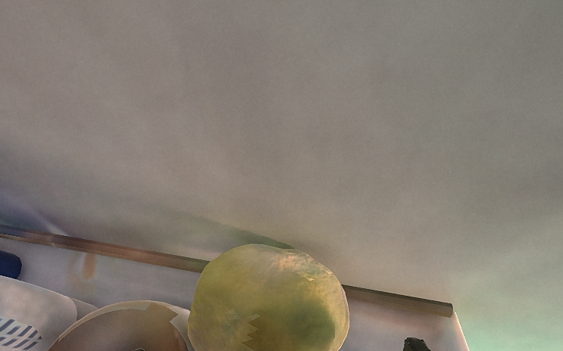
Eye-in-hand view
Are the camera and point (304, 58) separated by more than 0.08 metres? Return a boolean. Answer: False
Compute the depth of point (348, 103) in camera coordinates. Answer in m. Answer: Approx. 0.059 metres.
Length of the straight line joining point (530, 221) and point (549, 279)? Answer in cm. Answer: Approx. 4.6 centimetres.
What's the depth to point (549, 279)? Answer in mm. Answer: Approx. 106 millimetres.
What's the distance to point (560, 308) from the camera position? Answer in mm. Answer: Approx. 126 millimetres.
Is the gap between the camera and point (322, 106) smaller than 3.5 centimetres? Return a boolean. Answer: False
